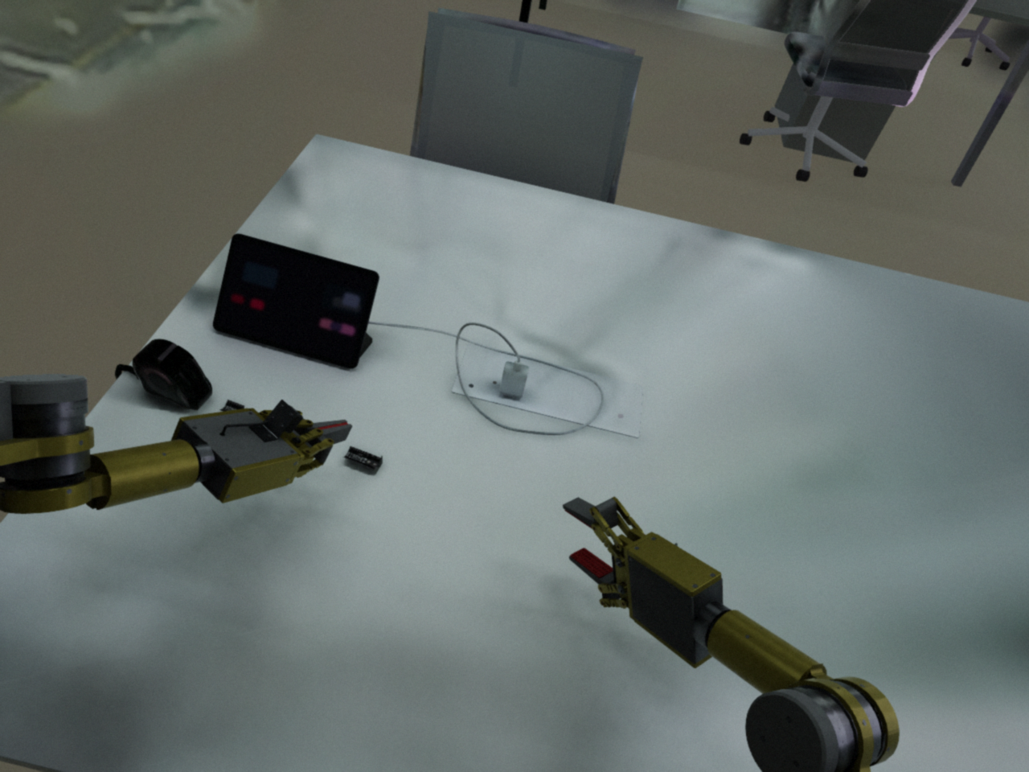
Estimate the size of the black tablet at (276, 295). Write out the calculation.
True size ≈ 23.0 cm
Endpoints: (222, 280), (368, 321)
Size in pixels = √((368 − 222)² + (321 − 280)²) = 152 px
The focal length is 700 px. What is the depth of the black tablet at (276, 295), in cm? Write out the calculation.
Distance = focal length × true size ÷ size in pixels = 700 × 23.0 ÷ 152 = 105.9 cm
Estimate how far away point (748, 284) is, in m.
1.35
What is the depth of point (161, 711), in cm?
70.4
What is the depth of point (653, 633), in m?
0.71
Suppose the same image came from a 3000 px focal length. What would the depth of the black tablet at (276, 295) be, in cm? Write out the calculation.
Distance = focal length × true size ÷ size in pixels = 3000 × 23.0 ÷ 152 = 453.9 cm
